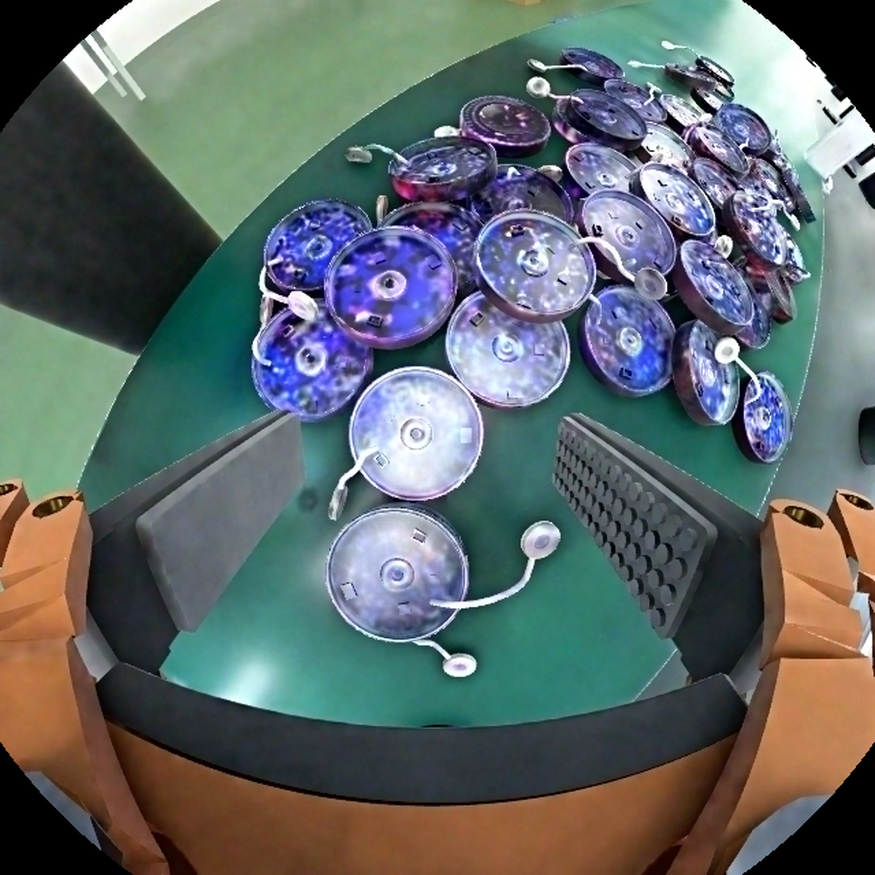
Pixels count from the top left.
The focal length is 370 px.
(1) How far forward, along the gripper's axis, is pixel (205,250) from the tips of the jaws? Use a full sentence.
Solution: Along the gripper's pointing direction, pixel (205,250) lies ahead of the fingertips by 18.7 centimeters.
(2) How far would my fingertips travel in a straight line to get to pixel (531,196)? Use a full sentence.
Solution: Pixel (531,196) is located 16.8 centimeters from the end effector's fingertips.
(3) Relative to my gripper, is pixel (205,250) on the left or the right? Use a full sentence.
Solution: To bring the tool in line with pixel (205,250), nudge it left.
